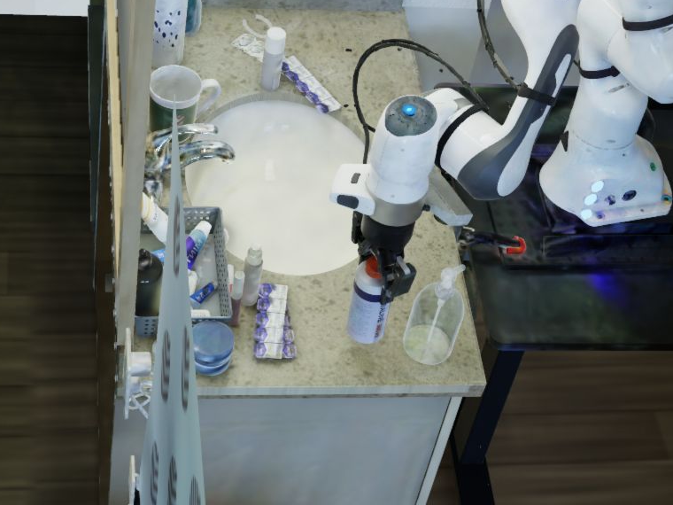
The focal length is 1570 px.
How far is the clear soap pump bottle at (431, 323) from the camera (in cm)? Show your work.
Actual size ≈ 7.8 cm
Edge pixels: (409, 316), (457, 332)
Apparent size = √((457 - 409)² + (332 - 316)²) = 51 px
Distance = focal length · actual size / apparent size = 1570 · 7.8 / 51 = 240.1 cm
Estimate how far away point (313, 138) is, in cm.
283.6
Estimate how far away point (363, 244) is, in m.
2.28
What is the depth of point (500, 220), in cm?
263.3
